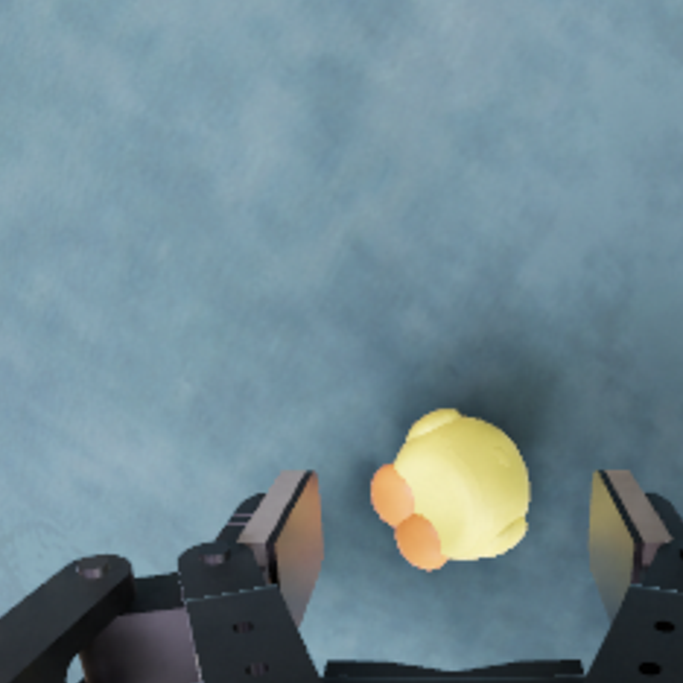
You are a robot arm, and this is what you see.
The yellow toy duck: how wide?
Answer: 0.03 m.
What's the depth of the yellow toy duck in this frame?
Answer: 0.16 m.
